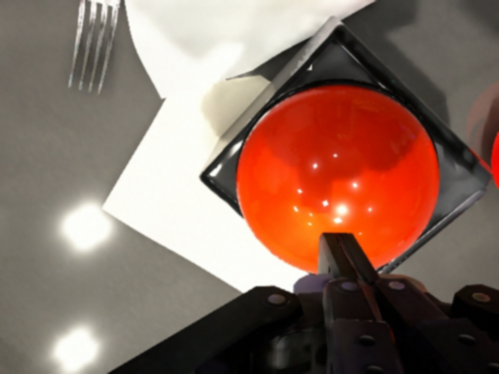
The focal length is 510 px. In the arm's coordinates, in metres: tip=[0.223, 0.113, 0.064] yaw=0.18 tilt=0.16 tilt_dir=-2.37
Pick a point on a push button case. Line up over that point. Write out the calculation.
Push button case: at (342, 173)
Where the gripper would land: (329, 214)
Offset right in the picture ≈ 0.004 m
Offset up in the picture ≈ 0.017 m
Picture right, in the arm's axes = (cos(yaw), sin(yaw)) = (cos(0.18), sin(0.18)) = (0.984, 0.179)
Picture up, in the arm's axes = (-sin(yaw), cos(yaw)) = (-0.179, 0.984)
Move = offset right × picture right + offset up × picture up = 0.004 × (0.984, 0.179) + 0.017 × (-0.179, 0.984) = (0.001, 0.017) m
New position = tip + move = (0.223, 0.113) + (0.001, 0.017) = (0.224, 0.130) m
Length of the move = √(0.001² + 0.017²) = 0.017 m
Lined up before moving (within 0.02 m)? 0.017 < 0.02, so yes
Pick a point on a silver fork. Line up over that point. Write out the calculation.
Silver fork: at (91, 29)
Where the gripper would land: (329, 214)
Offset right in the picture ≈ -0.140 m
Offset up in the picture ≈ 0.059 m
Picture right, in the arm's axes = (cos(yaw), sin(yaw)) = (cos(0.18), sin(0.18)) = (0.984, 0.179)
Picture up, in the arm's axes = (-sin(yaw), cos(yaw)) = (-0.179, 0.984)
Move = offset right × picture right + offset up × picture up = -0.140 × (0.984, 0.179) + 0.059 × (-0.179, 0.984) = (-0.148, 0.033) m
New position = tip + move = (0.223, 0.113) + (-0.148, 0.033) = (0.075, 0.146) m
Length of the move = √((-0.148)² + 0.033²) = 0.152 m
Lined up before moving (within 0.02 m)? 0.152 ≥ 0.02, so no
